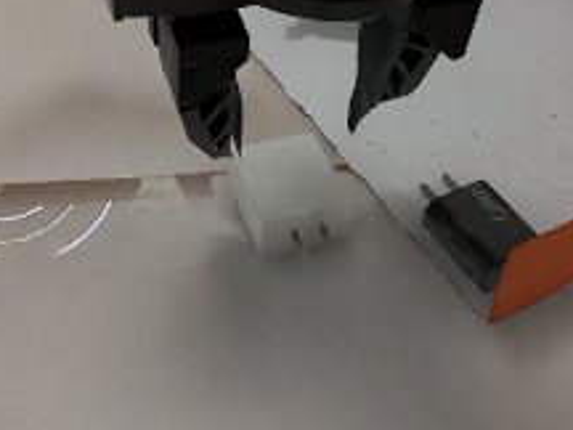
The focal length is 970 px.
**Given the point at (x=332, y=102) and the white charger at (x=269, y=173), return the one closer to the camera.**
white charger at (x=269, y=173)

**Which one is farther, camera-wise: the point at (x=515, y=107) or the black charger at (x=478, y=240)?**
point at (x=515, y=107)

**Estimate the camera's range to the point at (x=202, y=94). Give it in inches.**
13.4

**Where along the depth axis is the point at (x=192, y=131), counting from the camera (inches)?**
14.5

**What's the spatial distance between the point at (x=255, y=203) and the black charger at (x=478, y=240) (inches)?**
3.7

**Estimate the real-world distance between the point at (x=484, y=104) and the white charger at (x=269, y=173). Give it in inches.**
5.4

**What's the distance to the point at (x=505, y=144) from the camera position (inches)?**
18.6

